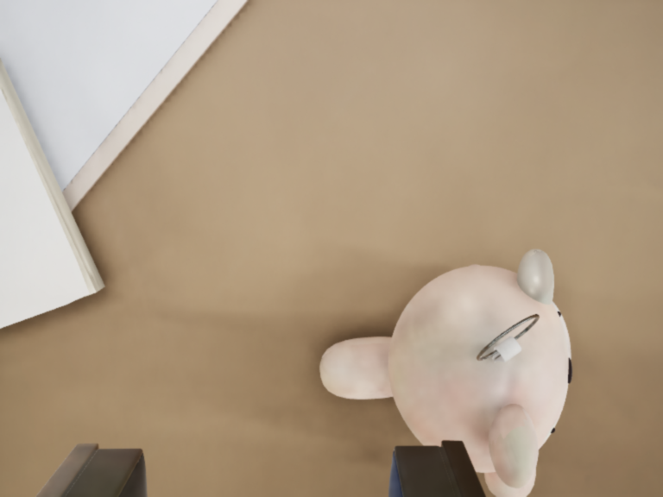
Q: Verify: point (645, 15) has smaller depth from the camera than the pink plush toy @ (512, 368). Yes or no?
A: No
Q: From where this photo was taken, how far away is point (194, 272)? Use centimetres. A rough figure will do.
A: About 33 cm
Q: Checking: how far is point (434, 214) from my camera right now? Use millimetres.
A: About 333 mm
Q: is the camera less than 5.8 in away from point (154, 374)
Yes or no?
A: No
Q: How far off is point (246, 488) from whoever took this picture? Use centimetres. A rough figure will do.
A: About 35 cm
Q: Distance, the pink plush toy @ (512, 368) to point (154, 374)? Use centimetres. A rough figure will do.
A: About 17 cm
